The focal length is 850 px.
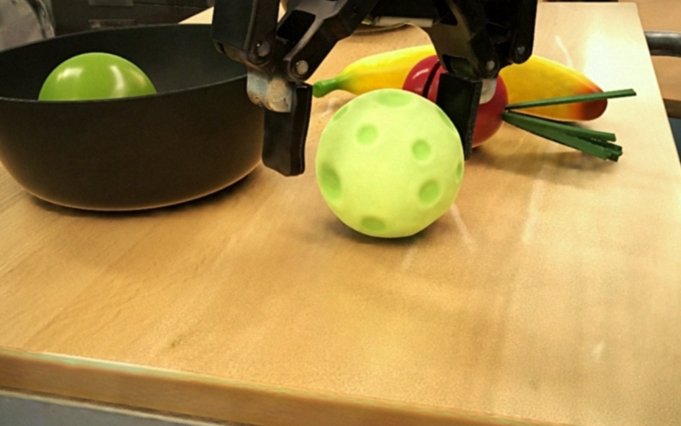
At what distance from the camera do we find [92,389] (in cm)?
30.1

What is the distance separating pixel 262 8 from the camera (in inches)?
11.72

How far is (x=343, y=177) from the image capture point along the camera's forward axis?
13.79 inches

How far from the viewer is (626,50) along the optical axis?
0.68 m

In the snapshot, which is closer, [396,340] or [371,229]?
[396,340]

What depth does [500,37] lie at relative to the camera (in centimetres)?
38.6

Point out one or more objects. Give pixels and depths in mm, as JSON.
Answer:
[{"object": "light green cratered ball", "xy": [395, 153], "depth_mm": 343}, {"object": "red radish", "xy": [584, 142], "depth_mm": 431}]

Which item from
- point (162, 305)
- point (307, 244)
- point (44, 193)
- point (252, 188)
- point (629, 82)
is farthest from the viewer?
point (629, 82)

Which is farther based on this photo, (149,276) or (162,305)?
(149,276)

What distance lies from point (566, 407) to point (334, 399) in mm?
72

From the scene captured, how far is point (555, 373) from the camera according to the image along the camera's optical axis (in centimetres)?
28.0

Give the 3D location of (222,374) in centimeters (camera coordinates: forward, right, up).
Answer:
(28.5, -4.0, -5.5)

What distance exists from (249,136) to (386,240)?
3.48 inches

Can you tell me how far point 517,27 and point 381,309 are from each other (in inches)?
5.71

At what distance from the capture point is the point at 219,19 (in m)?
0.31

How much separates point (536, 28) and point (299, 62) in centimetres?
50.7

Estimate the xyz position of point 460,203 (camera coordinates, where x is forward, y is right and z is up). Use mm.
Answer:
(411, 58, 4)

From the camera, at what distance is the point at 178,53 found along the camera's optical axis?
518mm
